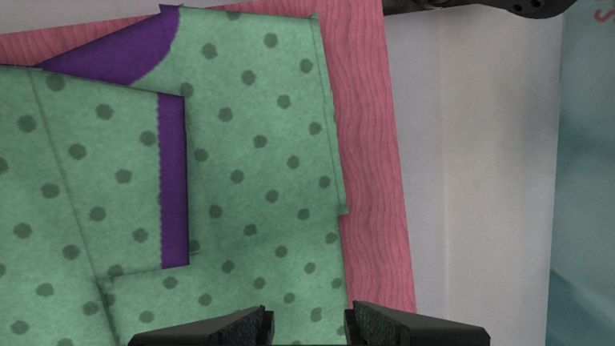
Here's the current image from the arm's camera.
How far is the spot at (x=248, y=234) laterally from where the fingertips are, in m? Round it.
left 0.04 meters

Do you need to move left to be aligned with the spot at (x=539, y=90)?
no

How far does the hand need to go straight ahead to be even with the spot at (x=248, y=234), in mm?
76 millimeters

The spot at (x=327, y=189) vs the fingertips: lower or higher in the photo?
higher

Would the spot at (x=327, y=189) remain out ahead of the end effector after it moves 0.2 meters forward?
no

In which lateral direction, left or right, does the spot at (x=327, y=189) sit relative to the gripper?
right

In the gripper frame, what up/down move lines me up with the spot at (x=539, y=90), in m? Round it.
up 0.12 meters

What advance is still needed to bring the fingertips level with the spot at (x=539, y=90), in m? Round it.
0.26 meters

